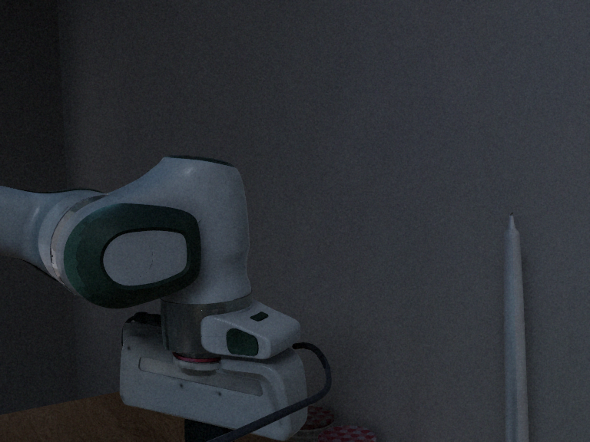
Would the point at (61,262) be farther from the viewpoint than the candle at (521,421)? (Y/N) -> N
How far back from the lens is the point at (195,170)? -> About 52.2 centimetres from the camera.
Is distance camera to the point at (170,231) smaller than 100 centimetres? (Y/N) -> Y
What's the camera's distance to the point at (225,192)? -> Estimated at 53.3 centimetres.
